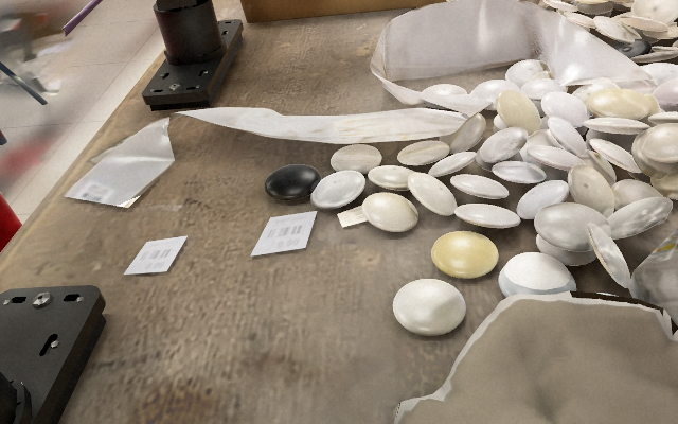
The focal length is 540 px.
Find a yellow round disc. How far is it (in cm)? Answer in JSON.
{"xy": [476, 253], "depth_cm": 33.7}
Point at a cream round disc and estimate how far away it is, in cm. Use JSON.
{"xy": [511, 100], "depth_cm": 41.8}
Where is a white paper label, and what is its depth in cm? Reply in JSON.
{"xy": [292, 226], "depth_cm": 39.0}
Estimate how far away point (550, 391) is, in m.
0.25
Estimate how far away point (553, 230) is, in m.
0.32
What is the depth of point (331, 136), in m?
0.45
